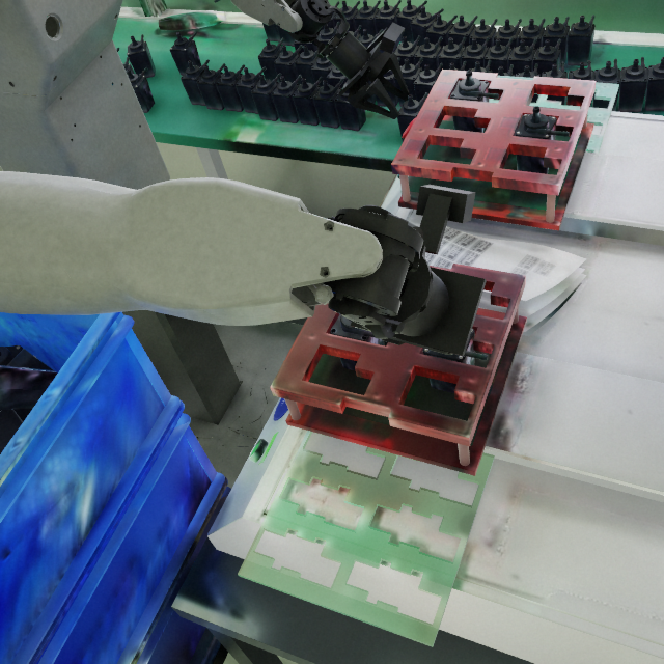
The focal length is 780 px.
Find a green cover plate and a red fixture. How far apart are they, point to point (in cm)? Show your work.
Green cover plate: pixel (405, 554), depth ≈ 74.6 cm
Red fixture: pixel (517, 204), depth ≈ 95.5 cm
Difference across the image ≈ 40.2 cm
Depth difference = 95.5 - 74.6 = 20.9 cm
Straight-line distance = sqrt(difference across the image^2 + depth difference^2) = sqrt(40.2^2 + 20.9^2) = 45.3 cm
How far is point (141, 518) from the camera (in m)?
0.859
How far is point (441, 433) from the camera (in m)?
0.703
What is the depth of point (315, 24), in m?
1.269
